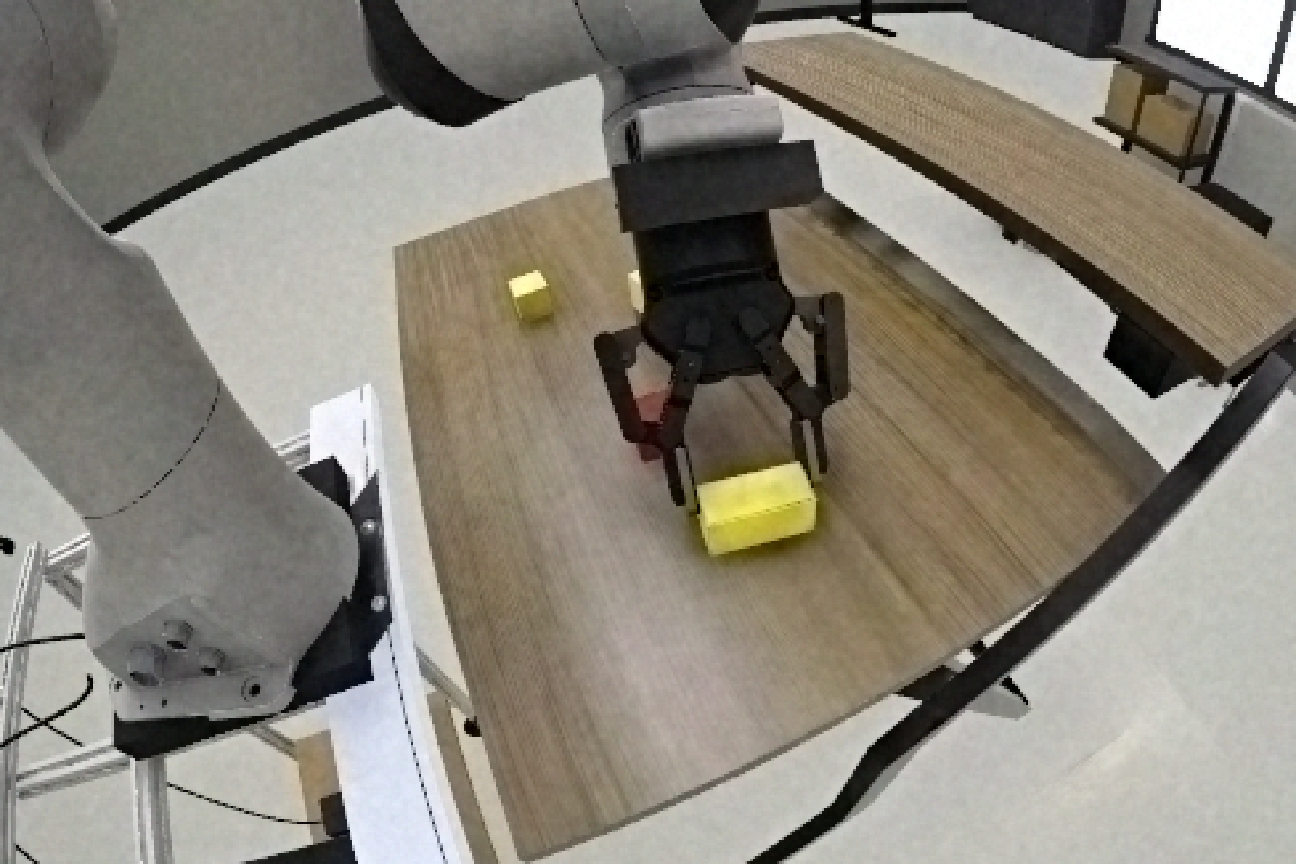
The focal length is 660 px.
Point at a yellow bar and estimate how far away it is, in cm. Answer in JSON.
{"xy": [740, 512], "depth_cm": 34.3}
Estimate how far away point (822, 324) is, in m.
0.351
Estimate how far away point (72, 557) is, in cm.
39.9
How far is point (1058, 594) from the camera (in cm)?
35.0
